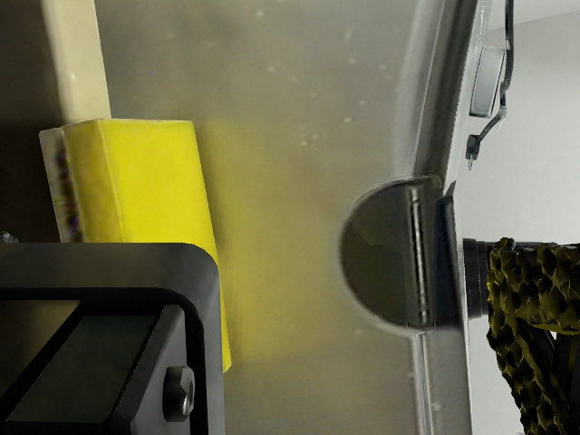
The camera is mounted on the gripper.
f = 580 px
[request] What lateral correction lines the TCP up with pixel (345, 14)?
[reply] Right: 1.2 in
[request] Homework: in the wrist camera image, how far above or below the gripper axis is pixel (413, 365)?
[reply] Down: 3.6 in
[request] Estimate how much forward motion is left before the fingertips draw level with pixel (378, 53).
[reply] Roughly 6.2 in
[request] Work out how much the end effector should move sideways and vertically to point at pixel (378, 53).
[reply] Right: 1.8 in, up: 1.7 in
[request] distance left right from fingers to pixel (413, 365)?
[reply] Right: 2.4 in
[request] How far forward is pixel (413, 365), measured from the fingertips along where the gripper points?
[reply] Roughly 4.8 in
